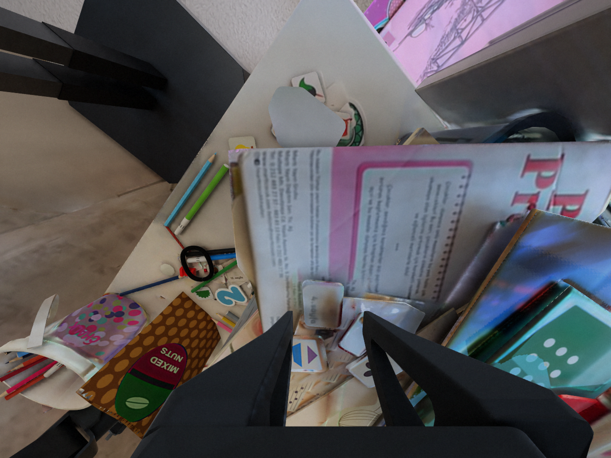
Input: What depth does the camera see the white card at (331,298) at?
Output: 0.129 m.
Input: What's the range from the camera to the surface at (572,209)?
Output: 0.121 m.
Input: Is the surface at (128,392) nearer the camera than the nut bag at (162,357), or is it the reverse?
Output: The surface at (128,392).
